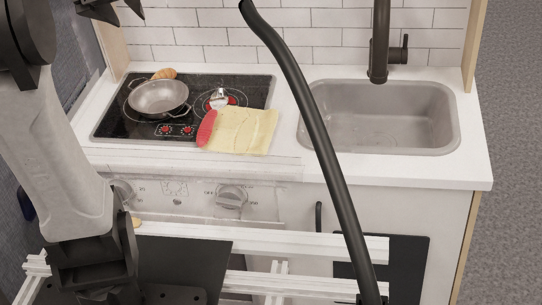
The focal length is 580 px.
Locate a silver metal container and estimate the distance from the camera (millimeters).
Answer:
[153,92], 978 millimeters

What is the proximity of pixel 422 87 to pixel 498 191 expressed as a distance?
31.80 inches

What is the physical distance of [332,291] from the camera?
0.671 m

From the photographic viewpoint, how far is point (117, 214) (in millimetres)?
591

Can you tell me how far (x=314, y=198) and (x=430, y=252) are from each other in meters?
0.211

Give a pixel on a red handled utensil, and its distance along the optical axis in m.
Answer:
(205,129), 0.881 m

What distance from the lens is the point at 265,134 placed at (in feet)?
2.885

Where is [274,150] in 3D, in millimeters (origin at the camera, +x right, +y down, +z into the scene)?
(5, -4, 866)

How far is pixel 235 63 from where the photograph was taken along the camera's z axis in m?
1.050

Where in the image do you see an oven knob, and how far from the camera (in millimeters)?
(233, 194), 868 millimeters

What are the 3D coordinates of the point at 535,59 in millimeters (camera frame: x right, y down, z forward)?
(956, -338, 2084)

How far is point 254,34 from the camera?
100.5 centimetres

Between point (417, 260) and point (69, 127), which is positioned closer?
point (69, 127)

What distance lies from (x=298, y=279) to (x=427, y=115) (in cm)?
43.7

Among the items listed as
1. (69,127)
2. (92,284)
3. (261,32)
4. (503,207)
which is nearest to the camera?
(261,32)

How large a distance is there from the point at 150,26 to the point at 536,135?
4.247 feet

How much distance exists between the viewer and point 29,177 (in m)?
0.476

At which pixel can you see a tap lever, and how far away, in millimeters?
[404,50], 945 millimeters

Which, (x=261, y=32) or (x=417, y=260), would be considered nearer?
(x=261, y=32)

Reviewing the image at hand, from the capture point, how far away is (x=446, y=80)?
0.961 meters

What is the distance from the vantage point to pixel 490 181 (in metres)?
0.783
